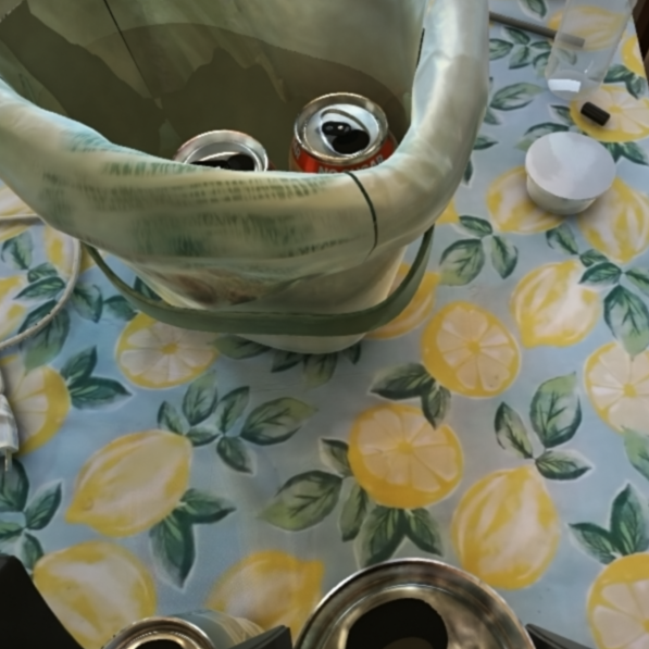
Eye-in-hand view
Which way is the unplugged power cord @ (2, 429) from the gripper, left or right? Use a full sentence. Aligning the TCP with the unplugged power cord @ (2, 429) requires a shift to the left.
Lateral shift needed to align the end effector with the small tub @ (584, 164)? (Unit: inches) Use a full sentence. Lining my fingers up with the small tub @ (584, 164) takes a sideways move of 6.2 in to the right.
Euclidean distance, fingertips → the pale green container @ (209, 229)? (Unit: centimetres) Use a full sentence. The distance separating the pale green container @ (209, 229) from the fingertips is 18.6 cm.
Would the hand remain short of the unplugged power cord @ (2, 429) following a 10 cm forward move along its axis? yes
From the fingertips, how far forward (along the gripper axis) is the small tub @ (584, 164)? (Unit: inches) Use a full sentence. The along-axis distance from the fingertips to the small tub @ (584, 164) works out to 15.9 in.
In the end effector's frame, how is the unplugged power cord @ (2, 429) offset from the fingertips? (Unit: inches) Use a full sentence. Move the gripper 10.5 in to the left, 3.4 in down and 9.0 in forward.
